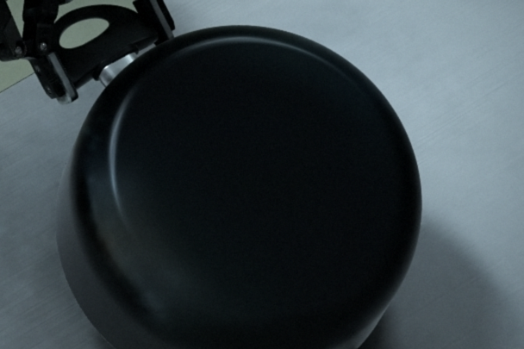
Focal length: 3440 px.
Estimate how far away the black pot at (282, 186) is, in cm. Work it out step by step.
True span ≈ 24.4 cm
Edges: (55, 231), (418, 235)
Apparent span = √((418 − 55)² + (235 − 231)²) = 363 px
Distance = focal length × true span ÷ apparent span = 3440 × 24.4 ÷ 363 = 231.2 cm
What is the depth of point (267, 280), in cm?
225.0
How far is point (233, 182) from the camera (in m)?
2.270
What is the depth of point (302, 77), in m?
2.304
